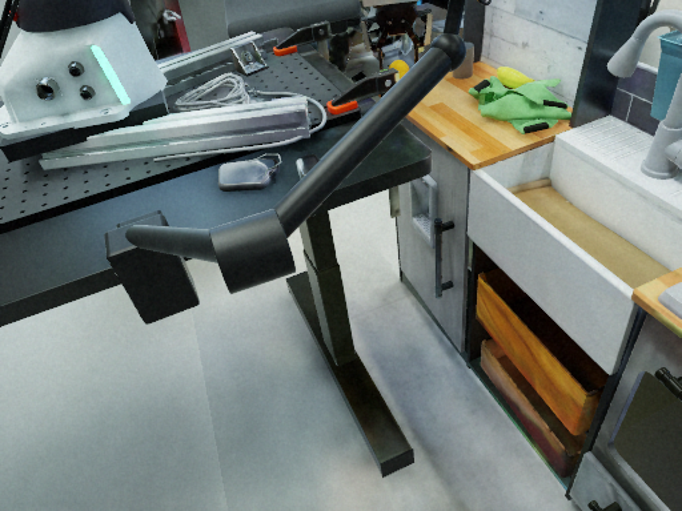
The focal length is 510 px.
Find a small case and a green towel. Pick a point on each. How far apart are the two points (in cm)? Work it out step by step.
Small case: pixel (260, 173), depth ≈ 61.4 cm
Green towel: pixel (542, 111), depth ≈ 89.0 cm
Offset in the image plane ≈ 47.2 cm
Depth offset = 89.0 - 61.4 = 27.6 cm
Distance = √(offset in the image plane² + depth offset²) = √(47.2² + 27.6²) = 54.7 cm
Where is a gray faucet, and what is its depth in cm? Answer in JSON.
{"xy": [632, 53], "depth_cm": 70.4}
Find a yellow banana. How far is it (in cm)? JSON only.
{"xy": [506, 75], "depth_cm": 100.0}
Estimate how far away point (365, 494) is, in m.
1.029
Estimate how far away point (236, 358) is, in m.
1.331
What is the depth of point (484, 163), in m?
0.841
